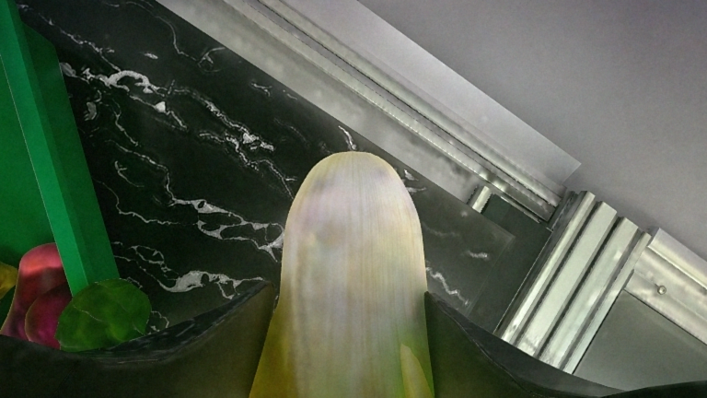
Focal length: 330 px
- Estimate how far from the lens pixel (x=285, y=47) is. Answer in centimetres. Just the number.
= 30.4
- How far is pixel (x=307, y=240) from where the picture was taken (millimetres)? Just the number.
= 133
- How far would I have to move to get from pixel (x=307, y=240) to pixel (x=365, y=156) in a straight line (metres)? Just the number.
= 0.046
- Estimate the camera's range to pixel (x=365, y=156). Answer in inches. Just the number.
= 5.9
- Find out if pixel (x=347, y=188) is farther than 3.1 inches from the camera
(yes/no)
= Yes.
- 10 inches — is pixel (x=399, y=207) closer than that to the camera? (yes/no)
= Yes.
